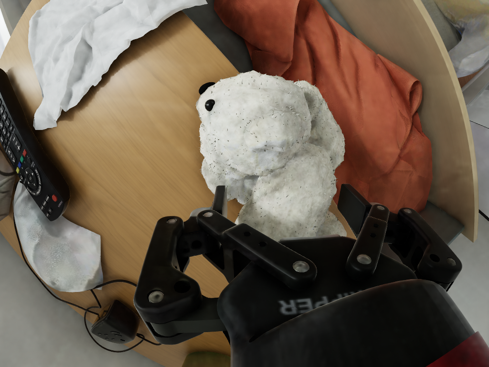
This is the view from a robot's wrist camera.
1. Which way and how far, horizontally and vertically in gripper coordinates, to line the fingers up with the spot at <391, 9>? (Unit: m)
right: 0.184 meters; up: 0.223 meters
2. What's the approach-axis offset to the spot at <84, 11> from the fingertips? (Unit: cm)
about 1.9 centimeters
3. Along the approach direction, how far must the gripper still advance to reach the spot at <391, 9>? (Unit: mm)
about 118 millimeters
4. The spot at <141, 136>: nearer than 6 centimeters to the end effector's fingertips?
no
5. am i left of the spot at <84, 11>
no
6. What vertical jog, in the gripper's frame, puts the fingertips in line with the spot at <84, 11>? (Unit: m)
up: 0.168 meters
